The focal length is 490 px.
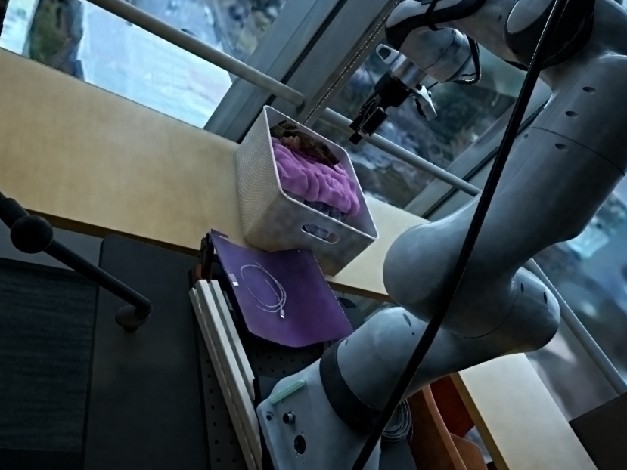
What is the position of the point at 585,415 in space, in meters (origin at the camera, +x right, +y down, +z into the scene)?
(0.813, 0.539, 1.510)

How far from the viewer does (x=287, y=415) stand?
0.69 m

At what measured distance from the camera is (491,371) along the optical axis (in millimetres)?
1415

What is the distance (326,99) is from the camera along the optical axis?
1.40m

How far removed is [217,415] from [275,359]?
0.566ft

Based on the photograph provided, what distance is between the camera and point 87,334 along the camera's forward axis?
153.0 cm

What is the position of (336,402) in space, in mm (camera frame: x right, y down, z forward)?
(30, 219, 646)

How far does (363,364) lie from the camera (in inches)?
24.78

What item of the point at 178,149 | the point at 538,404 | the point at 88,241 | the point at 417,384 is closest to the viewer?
the point at 417,384

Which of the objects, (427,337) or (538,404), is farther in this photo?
(538,404)

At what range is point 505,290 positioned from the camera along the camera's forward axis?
537mm

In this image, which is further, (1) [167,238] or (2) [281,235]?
(2) [281,235]

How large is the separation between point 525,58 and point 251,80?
867 millimetres

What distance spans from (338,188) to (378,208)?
1.764ft

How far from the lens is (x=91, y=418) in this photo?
2.019 ft

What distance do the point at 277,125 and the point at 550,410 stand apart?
1153 millimetres

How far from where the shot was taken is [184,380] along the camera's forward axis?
738 mm

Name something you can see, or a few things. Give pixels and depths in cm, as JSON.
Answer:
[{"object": "brown plush toy", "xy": [318, 152], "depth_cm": 123.1}, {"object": "purple sheet", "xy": [325, 315], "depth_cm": 97.2}]
